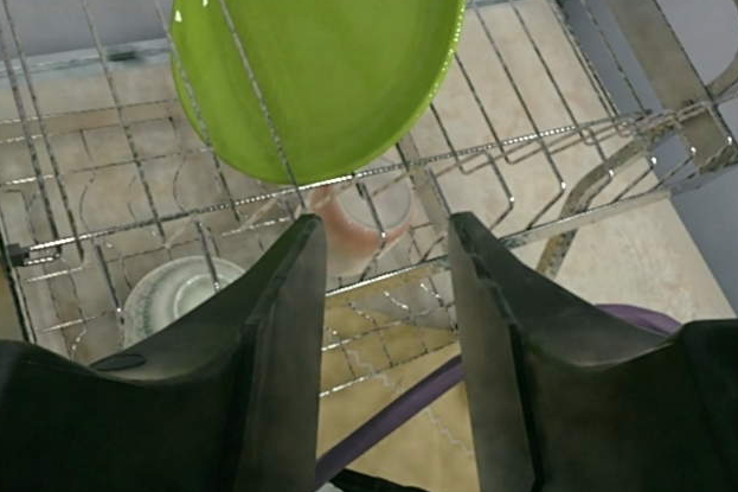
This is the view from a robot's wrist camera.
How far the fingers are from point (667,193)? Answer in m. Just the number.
0.260
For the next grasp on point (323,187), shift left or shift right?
left
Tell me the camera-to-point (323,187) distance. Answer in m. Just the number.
0.528
